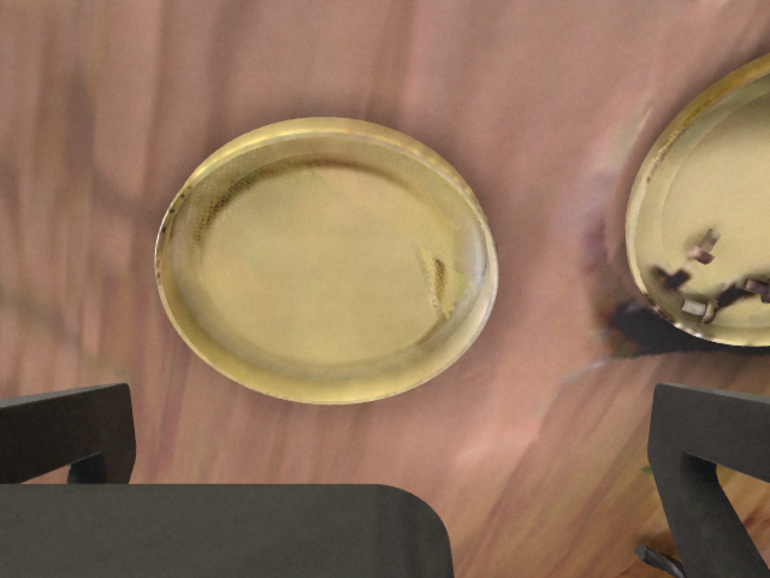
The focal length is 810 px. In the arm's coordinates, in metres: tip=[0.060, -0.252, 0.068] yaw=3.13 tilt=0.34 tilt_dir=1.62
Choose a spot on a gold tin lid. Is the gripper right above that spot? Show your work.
Gold tin lid: at (272, 275)
Where the gripper would land: (386, 274)
Gap right in the image ≈ -0.024 m
Gap up in the image ≈ 0.001 m
Image right, in the arm's axes = (cos(yaw), sin(yaw)) = (cos(3.13), sin(3.13)) = (-1.000, 0.012)
Image up, in the arm's axes = (-sin(yaw), cos(yaw)) = (-0.012, -1.000)
Move = gap right × image right + gap up × image up = -0.024 × (-1.000, 0.012) + 0.001 × (-0.012, -1.000) = (0.024, -0.001) m
New position = tip + move = (0.060, -0.252) + (0.024, -0.001) = (0.084, -0.253) m
Length of the move = √(0.024² + (-0.001)²) = 0.024 m
Lined up (within 0.02 m)? 0.024 ≥ 0.02, so no
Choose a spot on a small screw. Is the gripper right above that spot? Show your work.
Small screw: at (703, 311)
Where the gripper would land: (386, 274)
Gap right in the image ≈ 0.069 m
Gap up in the image ≈ -0.008 m
Image right, in the arm's axes = (cos(yaw), sin(yaw)) = (cos(3.13), sin(3.13)) = (-1.000, 0.012)
Image up, in the arm's axes = (-sin(yaw), cos(yaw)) = (-0.012, -1.000)
Move = gap right × image right + gap up × image up = 0.069 × (-1.000, 0.012) + (-0.008) × (-0.012, -1.000) = (-0.069, 0.009) m
New position = tip + move = (0.060, -0.252) + (-0.069, 0.009) = (-0.009, -0.243) m
Length of the move = √((-0.069)² + 0.009²) = 0.070 m
Lined up (within 0.02 m)? 0.070 ≥ 0.02, so no
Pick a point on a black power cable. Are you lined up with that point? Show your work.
Black power cable: at (668, 567)
Where the gripper would land: (386, 274)
Gap right in the image ≈ 0.083 m
Gap up in the image ≈ -0.104 m
Image right, in the arm's axes = (cos(yaw), sin(yaw)) = (cos(3.13), sin(3.13)) = (-1.000, 0.012)
Image up, in the arm's axes = (-sin(yaw), cos(yaw)) = (-0.012, -1.000)
Move = gap right × image right + gap up × image up = 0.083 × (-1.000, 0.012) + (-0.104) × (-0.012, -1.000) = (-0.082, 0.105) m
New position = tip + move = (0.060, -0.252) + (-0.082, 0.105) = (-0.022, -0.147) m
Length of the move = √((-0.082)² + 0.105²) = 0.133 m
Lined up (within 0.02 m)? 0.133 ≥ 0.02, so no
